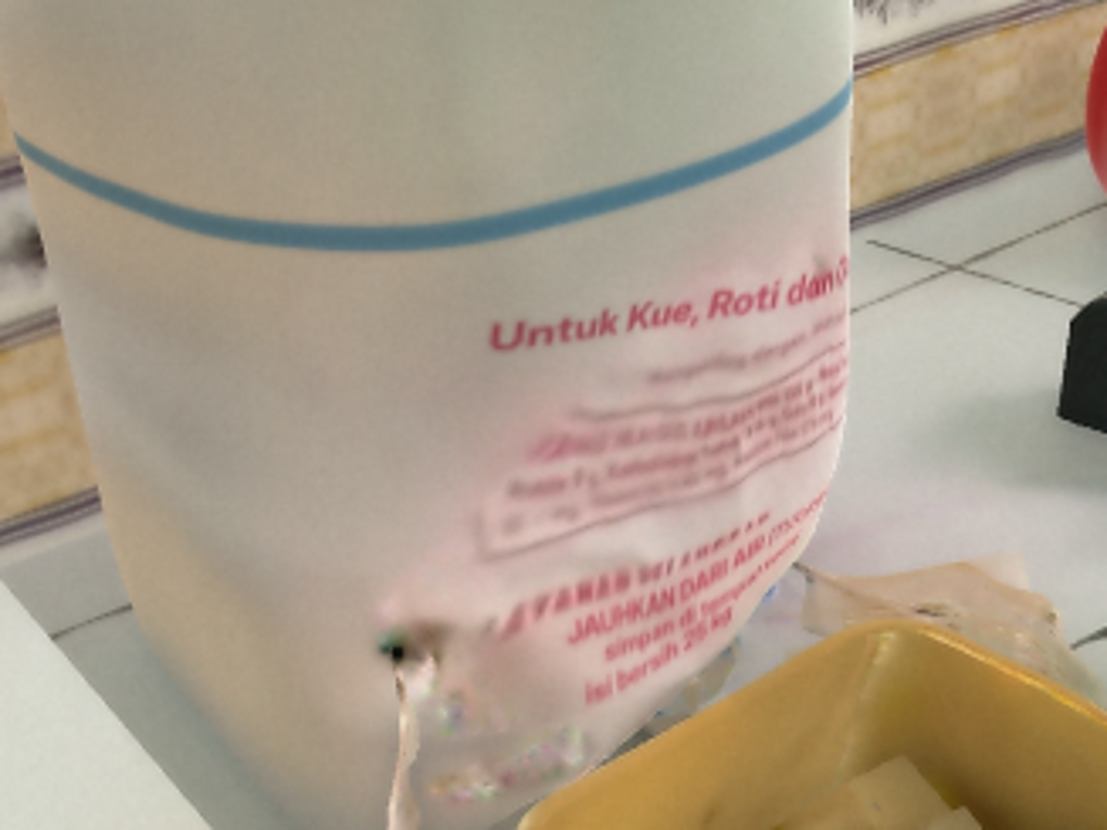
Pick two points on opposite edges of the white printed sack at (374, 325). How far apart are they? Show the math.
Physical size ~ 29.3 cm
Endpoints: (61, 325), (848, 325)
Size in the image = 848 - 61 = 787 px
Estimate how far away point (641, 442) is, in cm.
57.0
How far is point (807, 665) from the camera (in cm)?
50.5
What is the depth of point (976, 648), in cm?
49.7
